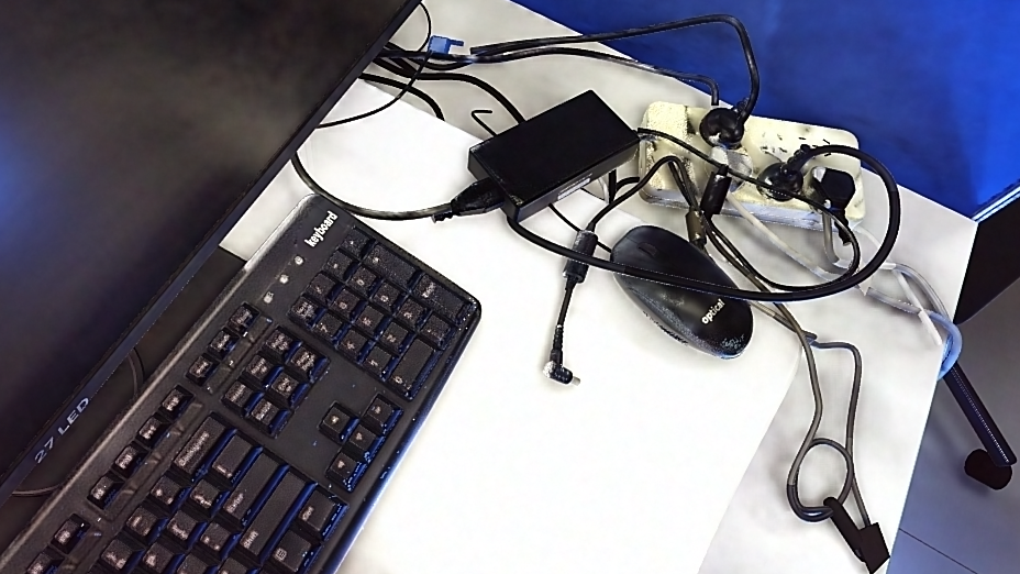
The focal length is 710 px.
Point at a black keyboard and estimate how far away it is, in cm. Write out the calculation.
Location: (198, 474)
Endpoints: (130, 399), (336, 570)
Size in the image = √((336 − 130)² + (570 − 399)²) = 268 px
Physical size ≈ 15.7 cm
Depth = focal length × physical size / size in the image = 710 × 15.7 / 268 = 41.6 cm
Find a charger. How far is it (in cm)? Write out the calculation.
Location: (531, 152)
Endpoints: (540, 113), (582, 187)
Size in the image = √((582 − 540)² + (187 − 113)²) = 85 px
Physical size ≈ 6.7 cm
Depth = focal length × physical size / size in the image = 710 × 6.7 / 85 = 56.0 cm
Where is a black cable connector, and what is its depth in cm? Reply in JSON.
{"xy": [860, 540], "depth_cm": 49.2}
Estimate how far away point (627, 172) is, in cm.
63.0
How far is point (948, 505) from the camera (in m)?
1.220
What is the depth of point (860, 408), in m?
0.545
